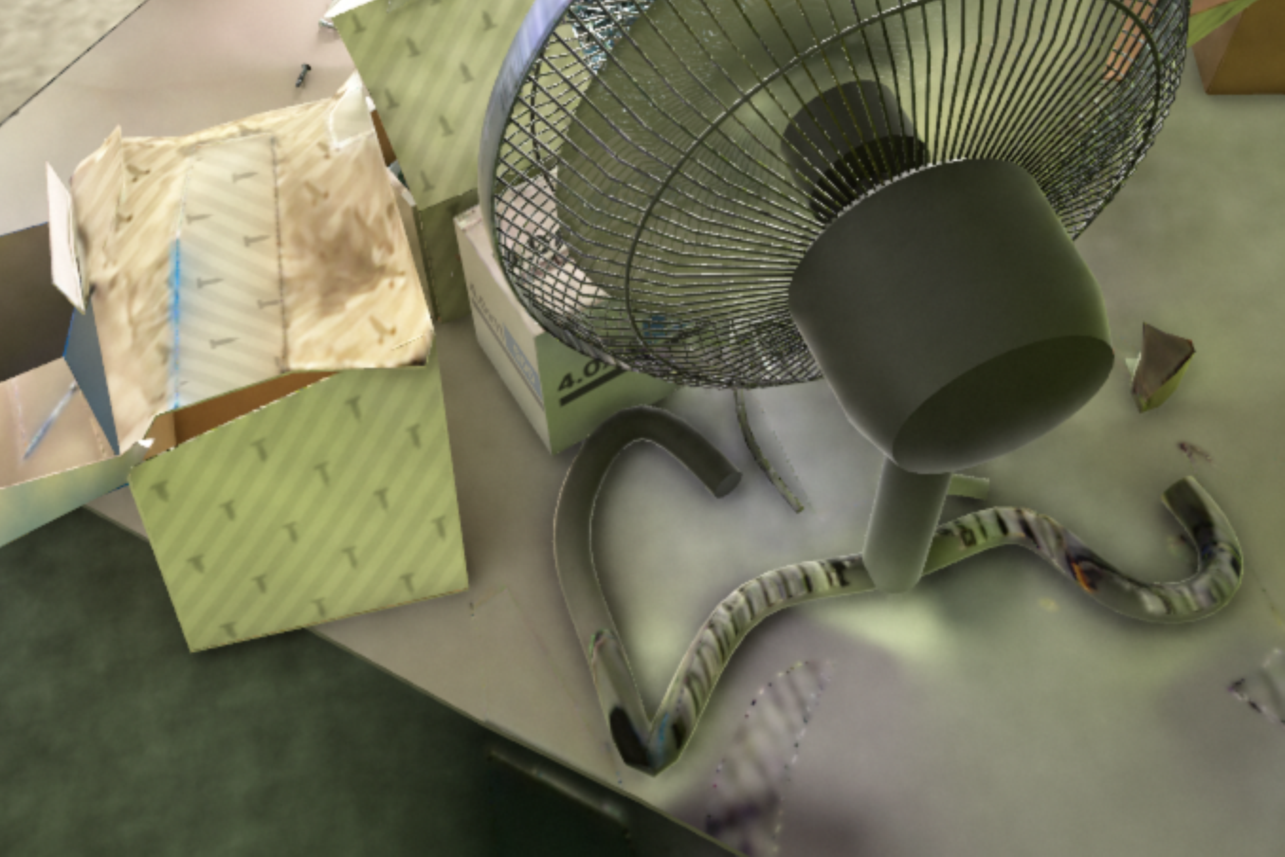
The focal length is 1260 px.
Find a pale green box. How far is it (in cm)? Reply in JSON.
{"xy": [321, 429], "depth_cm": 57.6}
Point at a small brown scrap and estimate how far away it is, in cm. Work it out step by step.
Location: (1147, 372)
Edges: (1137, 405), (1171, 333)
Span in pixels = √((1171 - 1137)² + (405 - 333)²) = 80 px
Real span ≈ 4.2 cm
Depth = focal length × real span / span in pixels = 1260 × 4.2 / 80 = 66.2 cm
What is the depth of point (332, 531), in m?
0.61
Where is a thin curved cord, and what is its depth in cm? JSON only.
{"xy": [760, 457], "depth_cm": 66.8}
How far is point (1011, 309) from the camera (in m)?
0.42
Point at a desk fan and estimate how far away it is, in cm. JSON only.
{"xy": [804, 188], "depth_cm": 51.3}
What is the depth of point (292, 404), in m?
0.56
